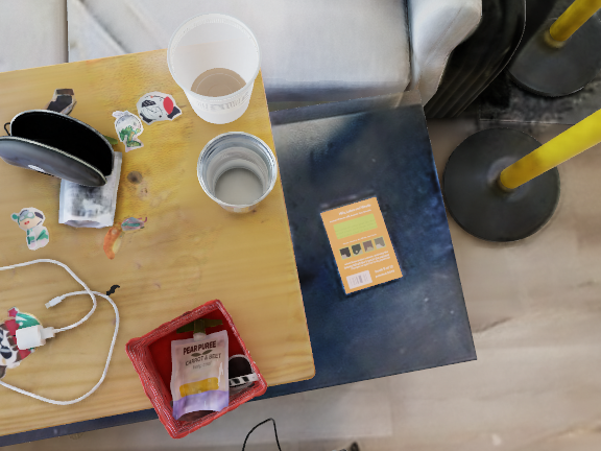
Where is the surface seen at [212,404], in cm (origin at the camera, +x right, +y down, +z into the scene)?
(-10.9, 22.1, 78.1)

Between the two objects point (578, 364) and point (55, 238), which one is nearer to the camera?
point (55, 238)

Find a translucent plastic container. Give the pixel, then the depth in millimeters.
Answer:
(224, 56), 899 millimeters

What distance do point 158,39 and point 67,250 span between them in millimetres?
824

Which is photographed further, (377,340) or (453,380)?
(453,380)

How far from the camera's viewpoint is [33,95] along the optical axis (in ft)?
2.967

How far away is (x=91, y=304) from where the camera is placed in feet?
2.824

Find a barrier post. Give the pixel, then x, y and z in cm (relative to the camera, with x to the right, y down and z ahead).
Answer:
[511, 204], at (61.1, -6.2, 185.7)

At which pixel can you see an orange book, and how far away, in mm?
[359, 246], 1444 mm

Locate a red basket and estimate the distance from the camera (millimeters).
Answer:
(155,373), 837 millimeters

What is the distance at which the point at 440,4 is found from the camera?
4.822 ft

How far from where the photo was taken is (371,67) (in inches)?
62.16

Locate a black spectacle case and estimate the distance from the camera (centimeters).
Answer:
[37, 129], 88.4 centimeters

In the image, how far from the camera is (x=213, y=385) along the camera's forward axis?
0.795m

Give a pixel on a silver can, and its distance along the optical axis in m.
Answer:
(223, 173), 0.904 m

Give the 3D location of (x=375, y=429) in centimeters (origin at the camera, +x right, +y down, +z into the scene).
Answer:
(20.7, 56.8, 177.4)

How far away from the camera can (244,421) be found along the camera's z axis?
68.85 inches

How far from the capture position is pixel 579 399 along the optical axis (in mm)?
1835

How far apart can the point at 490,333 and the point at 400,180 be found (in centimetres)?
63.7

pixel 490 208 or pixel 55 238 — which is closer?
pixel 55 238

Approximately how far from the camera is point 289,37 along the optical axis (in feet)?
5.110

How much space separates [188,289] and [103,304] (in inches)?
4.59

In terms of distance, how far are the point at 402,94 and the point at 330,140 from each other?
209 mm
